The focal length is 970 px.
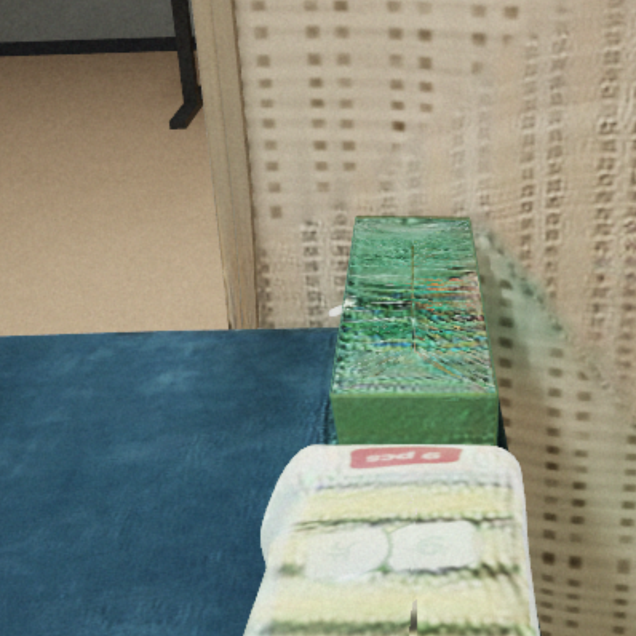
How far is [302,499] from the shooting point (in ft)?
1.44

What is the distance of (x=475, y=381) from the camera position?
0.48 metres

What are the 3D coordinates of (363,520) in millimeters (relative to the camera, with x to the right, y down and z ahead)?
(20, 84, 411)

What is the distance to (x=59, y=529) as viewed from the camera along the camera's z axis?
534 mm

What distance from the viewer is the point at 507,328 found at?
71.0 centimetres

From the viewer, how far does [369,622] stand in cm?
35.8

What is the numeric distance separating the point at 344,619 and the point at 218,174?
1.466 feet

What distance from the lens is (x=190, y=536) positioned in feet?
1.71

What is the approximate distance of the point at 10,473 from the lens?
1.916 feet

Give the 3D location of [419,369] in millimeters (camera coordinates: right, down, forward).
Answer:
(52, 26, 494)

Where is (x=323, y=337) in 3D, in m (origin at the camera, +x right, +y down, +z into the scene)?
(0.005, 0.014, 0.707)

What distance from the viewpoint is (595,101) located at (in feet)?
1.98

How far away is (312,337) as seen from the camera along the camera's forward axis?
709 mm
